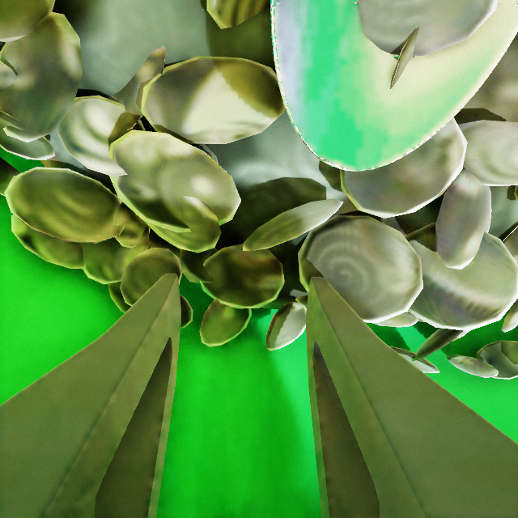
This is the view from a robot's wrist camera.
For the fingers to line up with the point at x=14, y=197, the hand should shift 0.05 m left.
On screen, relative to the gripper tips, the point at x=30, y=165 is higher.
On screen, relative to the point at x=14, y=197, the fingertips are lower.
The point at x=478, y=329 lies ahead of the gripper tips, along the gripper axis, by 0.02 m.
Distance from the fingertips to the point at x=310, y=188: 0.03 m.
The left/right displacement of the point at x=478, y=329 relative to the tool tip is 0.07 m right.
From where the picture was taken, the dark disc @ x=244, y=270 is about 0.12 m away.
